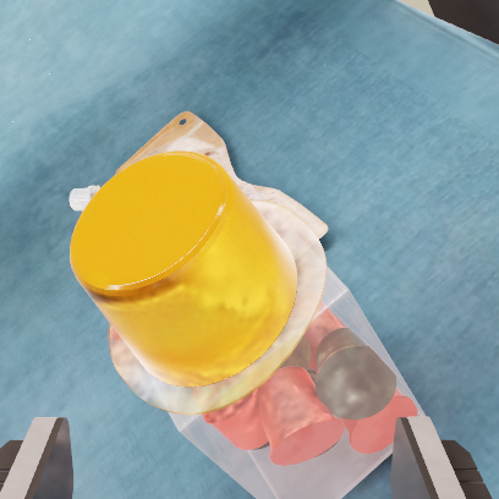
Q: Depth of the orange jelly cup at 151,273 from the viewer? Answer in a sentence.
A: That's 0.246 meters.
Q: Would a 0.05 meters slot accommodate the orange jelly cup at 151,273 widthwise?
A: No
